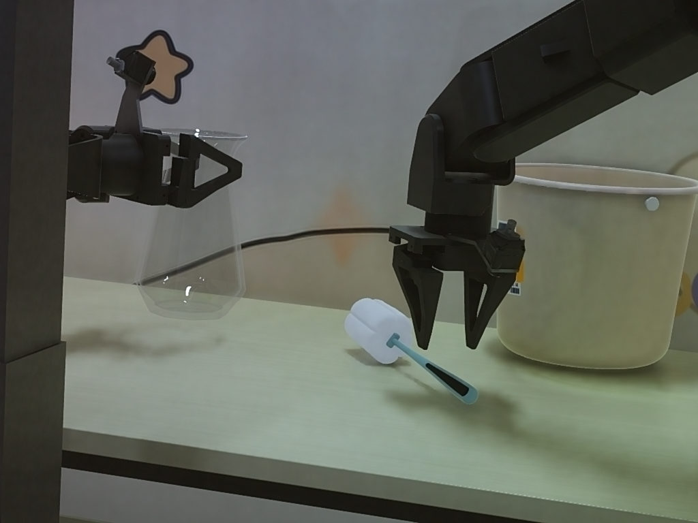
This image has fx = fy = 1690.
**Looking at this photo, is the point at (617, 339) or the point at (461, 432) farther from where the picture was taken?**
The point at (617, 339)

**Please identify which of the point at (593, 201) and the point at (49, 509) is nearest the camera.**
The point at (49, 509)

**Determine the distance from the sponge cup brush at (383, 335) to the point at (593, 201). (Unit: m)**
About 0.23m

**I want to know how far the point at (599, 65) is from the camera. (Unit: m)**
About 1.27m

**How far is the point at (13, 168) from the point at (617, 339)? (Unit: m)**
About 0.78m

